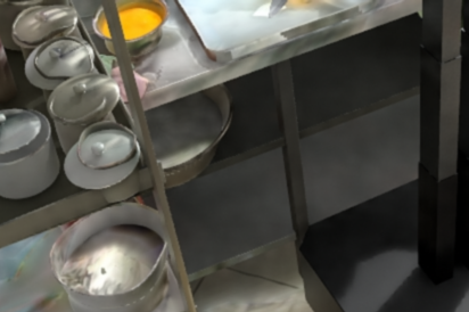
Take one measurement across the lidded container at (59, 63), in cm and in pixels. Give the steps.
True span ≈ 11.1 cm
Opposite edges: (30, 82), (90, 45)
Span in pixels = √((90 - 30)² + (82 - 45)²) = 70 px
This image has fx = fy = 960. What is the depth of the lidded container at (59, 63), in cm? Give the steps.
Depth = focal length · true span / span in pixels = 960 · 11.1 / 70 = 152.2 cm
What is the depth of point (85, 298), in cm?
162.8
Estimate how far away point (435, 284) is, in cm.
234.7
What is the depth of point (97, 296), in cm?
160.9
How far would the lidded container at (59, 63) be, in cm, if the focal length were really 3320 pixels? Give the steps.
Depth = focal length · true span / span in pixels = 3320 · 11.1 / 70 = 526.5 cm
